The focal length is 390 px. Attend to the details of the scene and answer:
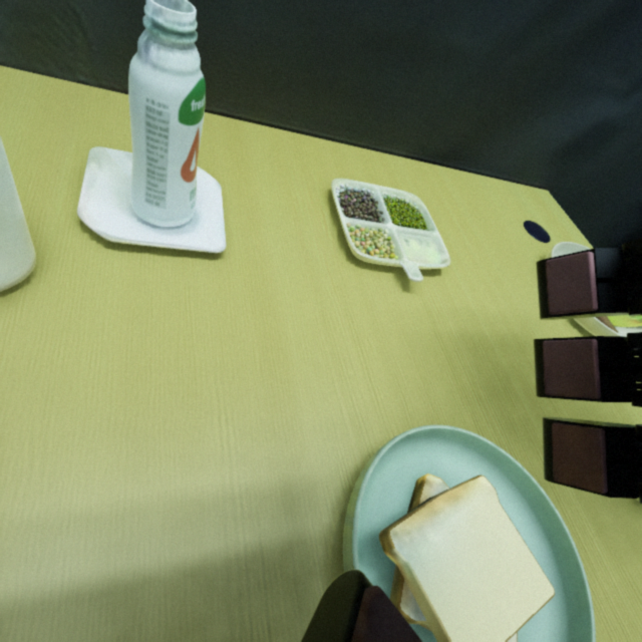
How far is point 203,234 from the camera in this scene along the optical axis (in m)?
0.429

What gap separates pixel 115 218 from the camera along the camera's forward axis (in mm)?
401

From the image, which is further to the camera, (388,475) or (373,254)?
(373,254)

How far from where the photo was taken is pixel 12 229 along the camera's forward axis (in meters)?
0.291

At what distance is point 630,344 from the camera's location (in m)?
0.152

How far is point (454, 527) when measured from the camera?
29.2 cm

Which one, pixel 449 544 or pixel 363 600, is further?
pixel 449 544

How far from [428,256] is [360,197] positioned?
132 mm

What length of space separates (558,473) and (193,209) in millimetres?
398

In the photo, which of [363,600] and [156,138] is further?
[156,138]

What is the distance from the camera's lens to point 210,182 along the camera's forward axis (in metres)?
0.477

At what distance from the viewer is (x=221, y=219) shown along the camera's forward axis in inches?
17.48

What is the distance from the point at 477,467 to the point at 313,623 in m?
0.326

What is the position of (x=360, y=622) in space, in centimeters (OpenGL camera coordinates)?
(0.9, -6.8, -8.9)

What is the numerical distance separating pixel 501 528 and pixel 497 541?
1.1 cm

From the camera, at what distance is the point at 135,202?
0.397 meters

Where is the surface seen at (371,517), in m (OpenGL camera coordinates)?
(0.041, -0.160, -0.319)
